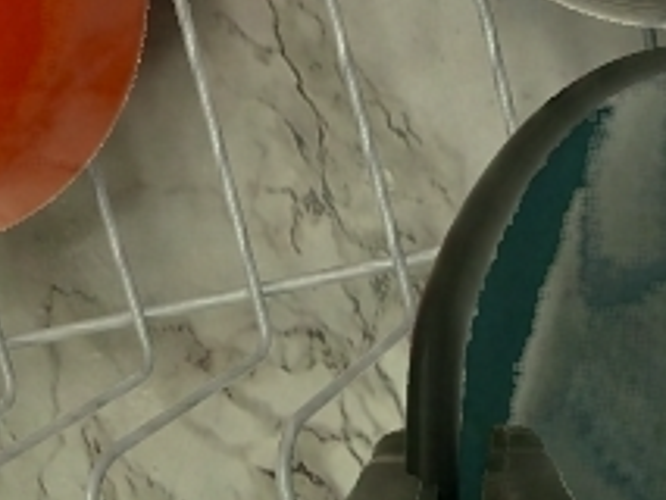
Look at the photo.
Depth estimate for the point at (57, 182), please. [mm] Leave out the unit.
316

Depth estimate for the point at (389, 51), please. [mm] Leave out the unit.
331

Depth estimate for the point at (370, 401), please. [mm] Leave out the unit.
349

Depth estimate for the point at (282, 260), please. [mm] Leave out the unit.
347

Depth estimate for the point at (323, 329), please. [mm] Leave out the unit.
348

